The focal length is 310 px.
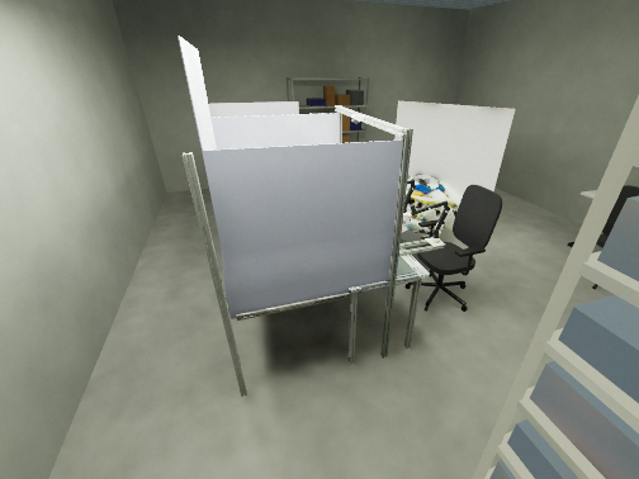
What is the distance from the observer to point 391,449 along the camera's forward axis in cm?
184.2

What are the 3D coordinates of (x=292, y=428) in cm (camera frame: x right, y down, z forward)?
(-16.4, 122.3, 199.4)

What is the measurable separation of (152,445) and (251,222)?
60.60 inches

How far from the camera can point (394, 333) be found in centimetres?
265.3

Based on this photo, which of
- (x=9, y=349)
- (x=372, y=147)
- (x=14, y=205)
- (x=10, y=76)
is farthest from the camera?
(x=10, y=76)

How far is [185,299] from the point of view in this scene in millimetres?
3196

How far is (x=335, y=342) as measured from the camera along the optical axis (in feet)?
8.54

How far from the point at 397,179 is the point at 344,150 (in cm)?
37.0

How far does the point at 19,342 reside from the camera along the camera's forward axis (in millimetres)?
1821

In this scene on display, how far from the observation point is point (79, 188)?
9.079 ft

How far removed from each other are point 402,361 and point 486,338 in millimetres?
805

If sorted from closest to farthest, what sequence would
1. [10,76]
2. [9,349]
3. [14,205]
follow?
[9,349]
[14,205]
[10,76]

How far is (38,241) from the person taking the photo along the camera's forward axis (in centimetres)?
212.9

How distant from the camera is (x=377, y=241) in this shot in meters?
1.92

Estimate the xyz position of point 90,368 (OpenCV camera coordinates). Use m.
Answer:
(-1.713, 0.973, 2.463)

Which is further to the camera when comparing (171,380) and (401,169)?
(171,380)

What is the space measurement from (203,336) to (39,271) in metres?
1.19

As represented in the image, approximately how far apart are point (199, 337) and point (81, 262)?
3.574 feet

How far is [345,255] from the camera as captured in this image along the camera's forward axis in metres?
1.91

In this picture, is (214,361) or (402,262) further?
(214,361)

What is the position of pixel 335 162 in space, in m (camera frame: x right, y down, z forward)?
(0.094, -0.406, 1.622)

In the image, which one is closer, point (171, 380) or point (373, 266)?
point (373, 266)

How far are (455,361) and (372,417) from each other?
840 mm
